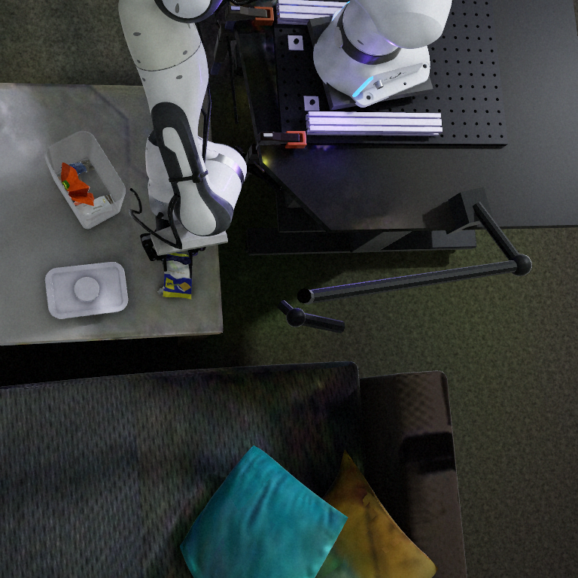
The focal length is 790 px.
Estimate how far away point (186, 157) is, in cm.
126.5
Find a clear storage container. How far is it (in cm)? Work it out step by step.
Pixel: (66, 147)
Endpoints: (62, 139), (110, 217)
Size in the image = √((110 - 62)² + (217 - 139)²) = 92 px
Real size ≈ 18.8 cm
Depth = focal length · real size / size in the image = 790 · 18.8 / 92 = 161.4 cm
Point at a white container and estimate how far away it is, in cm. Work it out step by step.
Pixel: (71, 293)
Endpoints: (46, 294), (126, 285)
Size in the image = √((126 - 46)² + (294 - 285)²) = 81 px
Real size ≈ 15.9 cm
Depth = focal length · real size / size in the image = 790 · 15.9 / 81 = 155.1 cm
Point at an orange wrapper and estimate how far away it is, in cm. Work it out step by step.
Pixel: (81, 190)
Endpoints: (62, 163), (87, 204)
Size in the image = √((87 - 62)² + (204 - 163)²) = 48 px
Real size ≈ 9.7 cm
Depth = focal length · real size / size in the image = 790 · 9.7 / 48 = 159.6 cm
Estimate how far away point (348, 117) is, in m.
1.462
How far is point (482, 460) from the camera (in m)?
2.263
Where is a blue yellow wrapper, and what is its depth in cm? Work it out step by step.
Pixel: (177, 271)
Endpoints: (164, 273), (191, 276)
Size in the image = √((191 - 164)² + (276 - 273)²) = 27 px
Real size ≈ 5.8 cm
Depth = focal length · real size / size in the image = 790 · 5.8 / 27 = 169.7 cm
